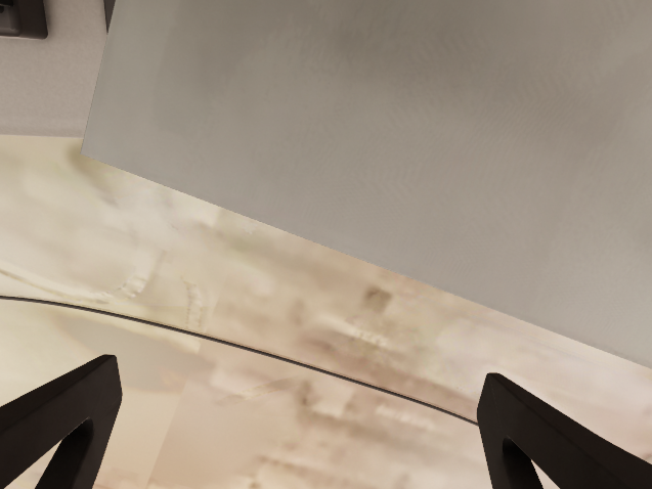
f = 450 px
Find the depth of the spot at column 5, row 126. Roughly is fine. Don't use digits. Seventy-five centimetres.
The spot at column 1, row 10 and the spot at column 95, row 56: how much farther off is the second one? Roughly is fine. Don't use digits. Eleven centimetres.
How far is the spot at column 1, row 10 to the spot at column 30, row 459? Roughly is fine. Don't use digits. Seventy-five centimetres.
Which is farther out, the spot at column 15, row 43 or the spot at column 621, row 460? The spot at column 15, row 43.
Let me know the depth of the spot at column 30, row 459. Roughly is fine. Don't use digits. Eight centimetres.
